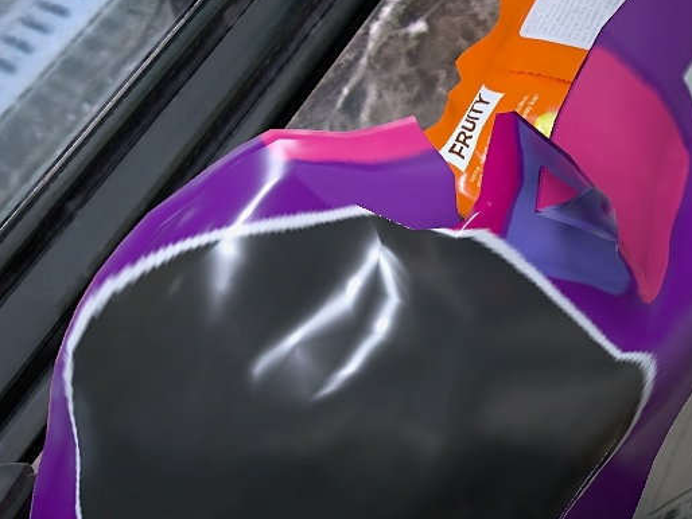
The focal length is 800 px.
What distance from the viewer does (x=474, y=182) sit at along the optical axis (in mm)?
240

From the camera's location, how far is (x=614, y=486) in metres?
0.072

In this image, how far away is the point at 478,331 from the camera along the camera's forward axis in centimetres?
6.2

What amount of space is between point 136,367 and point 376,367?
22mm

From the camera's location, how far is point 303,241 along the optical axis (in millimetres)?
66

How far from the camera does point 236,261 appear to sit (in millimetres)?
67

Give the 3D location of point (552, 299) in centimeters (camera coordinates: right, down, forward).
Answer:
(1.6, 0.3, 6.5)

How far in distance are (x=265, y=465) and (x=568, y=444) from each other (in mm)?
23

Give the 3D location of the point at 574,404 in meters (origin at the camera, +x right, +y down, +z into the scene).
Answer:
(0.017, 0.011, 0.062)

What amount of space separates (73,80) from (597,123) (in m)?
0.268

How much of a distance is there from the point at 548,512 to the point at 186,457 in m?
0.030

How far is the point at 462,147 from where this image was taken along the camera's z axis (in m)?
0.247

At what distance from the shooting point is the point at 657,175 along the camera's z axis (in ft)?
0.215

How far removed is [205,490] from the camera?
0.227ft

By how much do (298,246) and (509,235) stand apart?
1.7 cm

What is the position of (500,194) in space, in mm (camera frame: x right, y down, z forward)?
(12, -5, 65)

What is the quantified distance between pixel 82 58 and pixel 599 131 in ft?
0.895

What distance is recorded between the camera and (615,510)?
0.075 meters
